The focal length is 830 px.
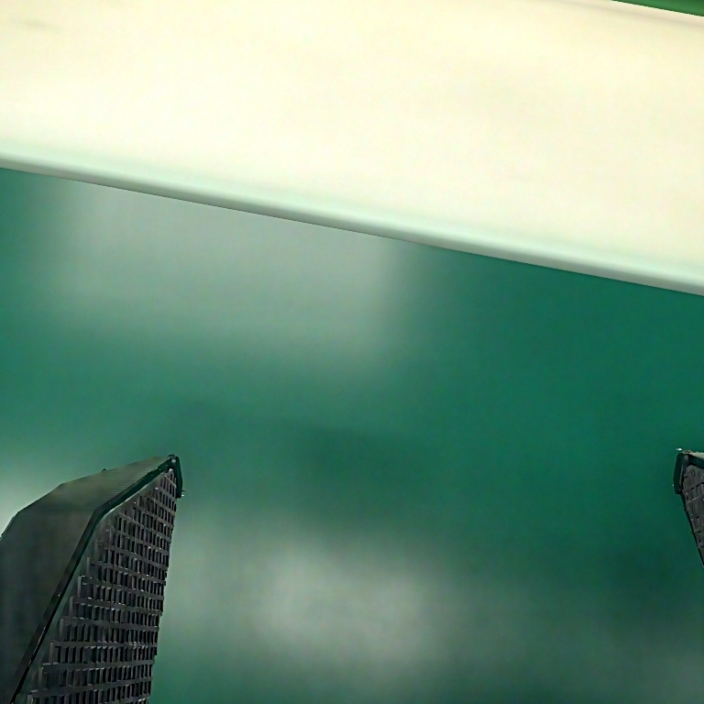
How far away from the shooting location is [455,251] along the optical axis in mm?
143

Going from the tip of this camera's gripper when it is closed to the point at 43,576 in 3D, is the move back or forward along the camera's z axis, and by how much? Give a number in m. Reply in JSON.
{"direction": "back", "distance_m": 0.039}

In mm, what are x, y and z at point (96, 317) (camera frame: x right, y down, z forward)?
(-43, -6, 141)

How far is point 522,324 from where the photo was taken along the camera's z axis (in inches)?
5.55

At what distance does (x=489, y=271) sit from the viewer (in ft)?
0.466

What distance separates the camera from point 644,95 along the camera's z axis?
14.6 cm

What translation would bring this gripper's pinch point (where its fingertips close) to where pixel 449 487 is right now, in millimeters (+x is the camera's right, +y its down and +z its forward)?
(8, 8, 35)

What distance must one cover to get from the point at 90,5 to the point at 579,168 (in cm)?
9.2

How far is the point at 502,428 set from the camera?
0.139m

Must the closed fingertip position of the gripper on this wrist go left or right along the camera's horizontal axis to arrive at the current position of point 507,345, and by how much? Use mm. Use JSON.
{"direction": "right", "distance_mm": 18}

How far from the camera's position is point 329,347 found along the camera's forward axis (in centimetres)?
14.0

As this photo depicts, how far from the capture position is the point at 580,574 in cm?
13.6

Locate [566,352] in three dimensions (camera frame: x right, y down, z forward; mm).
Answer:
(36, 0, 140)

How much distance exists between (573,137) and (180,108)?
6.9cm

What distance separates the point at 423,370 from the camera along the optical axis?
0.140m

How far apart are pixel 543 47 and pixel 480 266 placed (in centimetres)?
4.2

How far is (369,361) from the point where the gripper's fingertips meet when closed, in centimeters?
4.0

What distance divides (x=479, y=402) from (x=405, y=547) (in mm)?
27

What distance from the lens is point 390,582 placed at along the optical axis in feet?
0.444

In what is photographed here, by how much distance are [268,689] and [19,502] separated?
51 millimetres

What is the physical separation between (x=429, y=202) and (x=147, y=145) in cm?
5.0

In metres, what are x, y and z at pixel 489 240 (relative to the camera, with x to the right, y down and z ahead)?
(0.024, -0.019, 0.143)
